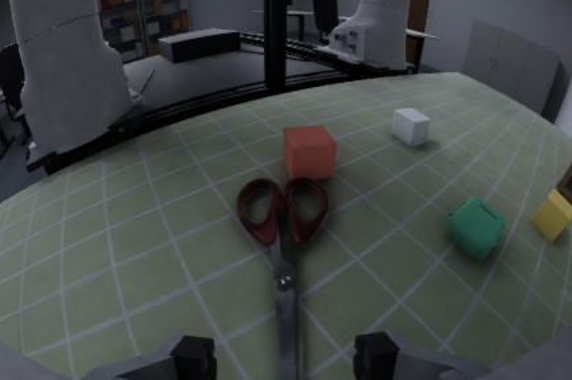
> Do you know how far the fingertips are from the red handled scissors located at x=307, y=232?
approximately 8.9 centimetres
> if the hand moves 33 centimetres straight ahead, does it still fall short of the white block located at x=405, y=126
Return a boolean.
false
> What's the depth of the green earphone case located at x=485, y=224 in this frame?
approximately 15.0 centimetres
> In the left-right direction, how far is the yellow block located at x=559, y=213 from the fingers?
right: 25.4 centimetres
> Project the fingertip-to-yellow block located at x=559, y=213 vector onto the approach axis: how long is it?
approximately 5.5 centimetres
> Is the closest approach of the TCP's axis to the orange block located at x=308, y=145 within 4 centimetres? Return a boolean.
false
